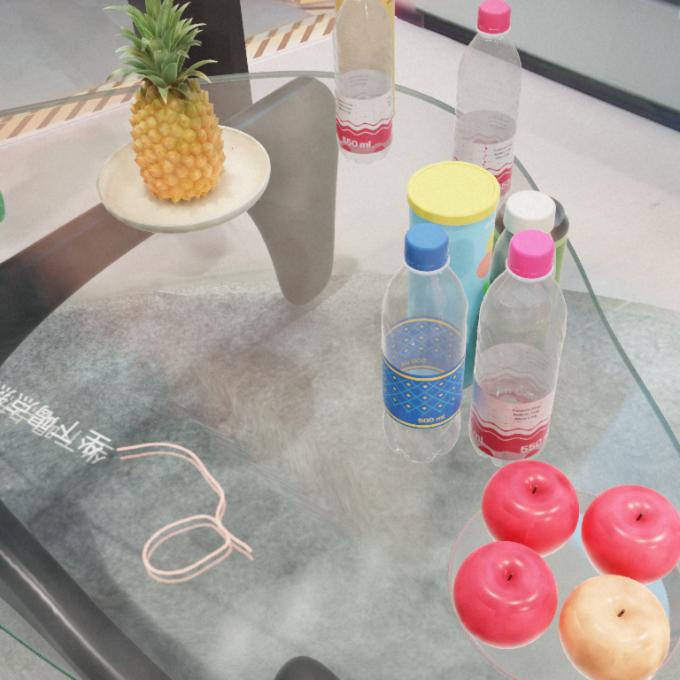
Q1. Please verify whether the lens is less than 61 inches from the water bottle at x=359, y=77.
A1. Yes

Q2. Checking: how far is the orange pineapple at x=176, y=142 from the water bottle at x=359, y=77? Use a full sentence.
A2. The direct distance between the orange pineapple at x=176, y=142 and the water bottle at x=359, y=77 works out to 8.1 inches.

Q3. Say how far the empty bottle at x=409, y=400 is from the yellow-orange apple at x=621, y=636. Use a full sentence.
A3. The distance from the empty bottle at x=409, y=400 to the yellow-orange apple at x=621, y=636 is 8.9 inches.

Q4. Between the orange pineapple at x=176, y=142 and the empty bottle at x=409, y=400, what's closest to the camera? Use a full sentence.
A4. In the depth comparison of the orange pineapple at x=176, y=142 and the empty bottle at x=409, y=400, the closer one is the empty bottle.

